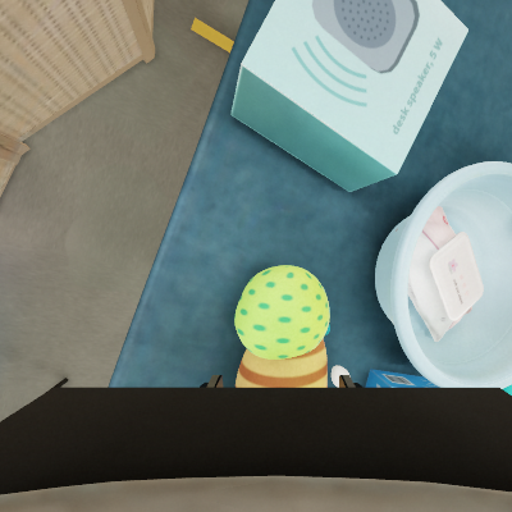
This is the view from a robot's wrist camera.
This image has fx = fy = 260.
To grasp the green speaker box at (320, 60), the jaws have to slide right.
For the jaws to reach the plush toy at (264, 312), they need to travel 0.6 inches to the left, 1.7 inches up and 1.6 inches forward.
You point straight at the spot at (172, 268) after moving 4.7 inches to the left and 3.1 inches up.
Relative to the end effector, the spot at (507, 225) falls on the right.
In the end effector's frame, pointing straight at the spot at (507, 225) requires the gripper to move up.
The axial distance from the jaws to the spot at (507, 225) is 6.0 inches.
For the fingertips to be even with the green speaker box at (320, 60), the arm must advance 1.3 inches.
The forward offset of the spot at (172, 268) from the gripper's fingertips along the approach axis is 3.6 inches.
